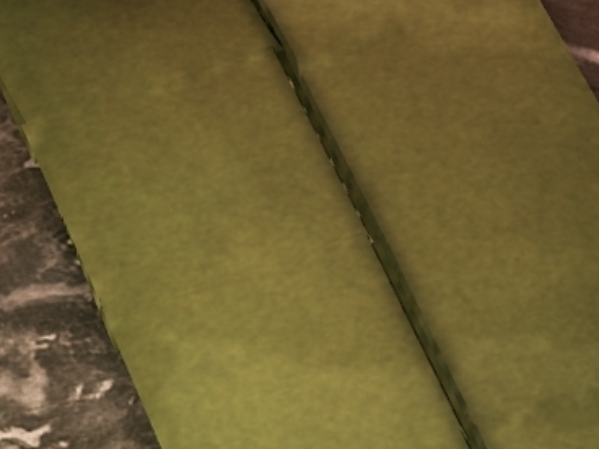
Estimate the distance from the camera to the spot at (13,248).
86.1 centimetres
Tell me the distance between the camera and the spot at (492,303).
83.6 centimetres
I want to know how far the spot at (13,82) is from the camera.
88.4 centimetres
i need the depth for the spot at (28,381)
83.6 centimetres
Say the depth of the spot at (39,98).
87.9 centimetres
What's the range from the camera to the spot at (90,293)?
85.2 centimetres
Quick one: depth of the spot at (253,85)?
88.1 centimetres
